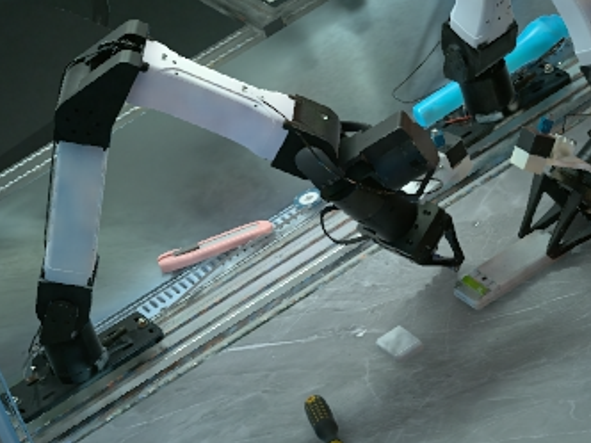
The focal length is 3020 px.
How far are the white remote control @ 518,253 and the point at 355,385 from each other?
0.25 meters
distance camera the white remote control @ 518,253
3.45 meters
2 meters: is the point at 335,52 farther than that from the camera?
yes
